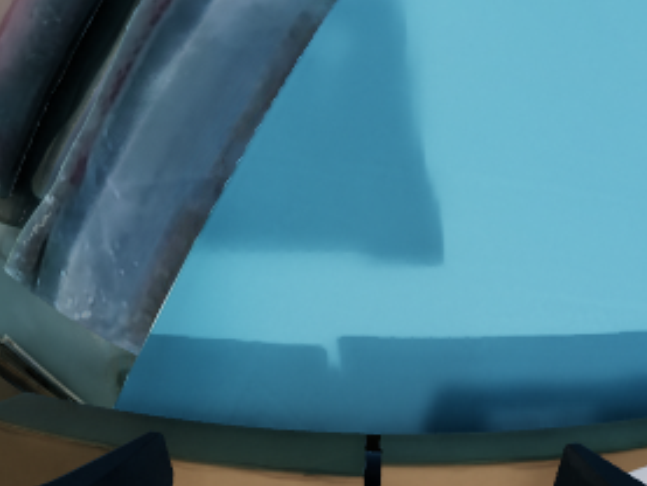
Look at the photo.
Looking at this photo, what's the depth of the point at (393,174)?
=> About 156 millimetres
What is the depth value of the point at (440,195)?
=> About 155 millimetres
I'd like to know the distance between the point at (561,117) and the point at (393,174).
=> About 57 millimetres
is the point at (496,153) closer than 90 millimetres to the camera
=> No
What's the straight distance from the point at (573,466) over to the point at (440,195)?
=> About 89 millimetres
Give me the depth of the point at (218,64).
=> About 306 millimetres
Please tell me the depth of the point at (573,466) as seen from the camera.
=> About 90 millimetres
